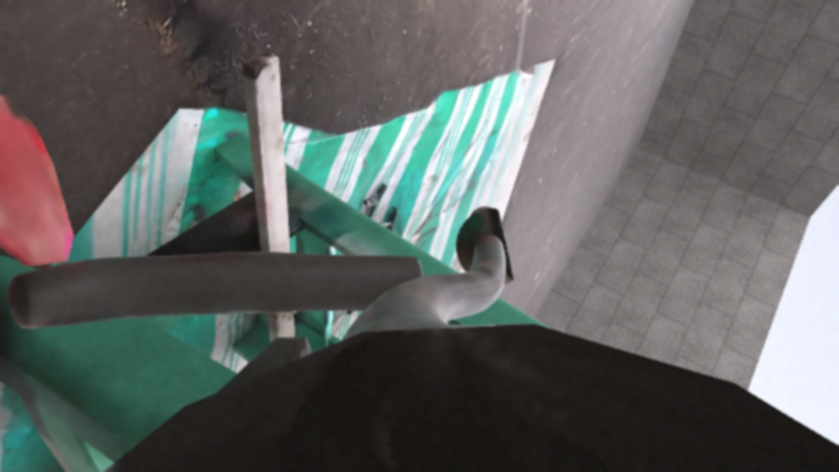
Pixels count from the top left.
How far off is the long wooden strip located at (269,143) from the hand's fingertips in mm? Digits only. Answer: 396
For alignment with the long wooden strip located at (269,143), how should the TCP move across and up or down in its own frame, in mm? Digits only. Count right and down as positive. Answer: (-115, 117)
